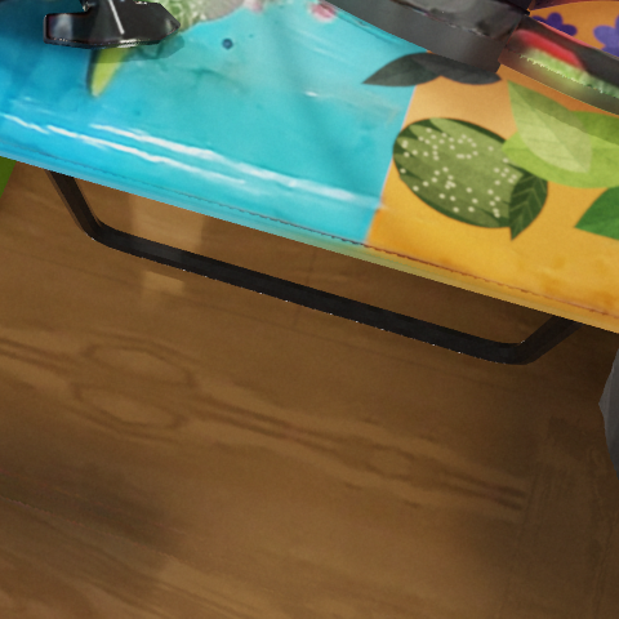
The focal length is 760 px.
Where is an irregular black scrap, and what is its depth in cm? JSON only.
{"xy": [154, 25], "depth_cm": 30.1}
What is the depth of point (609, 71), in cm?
27.3
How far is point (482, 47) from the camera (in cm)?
28.5
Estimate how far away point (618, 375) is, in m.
0.11
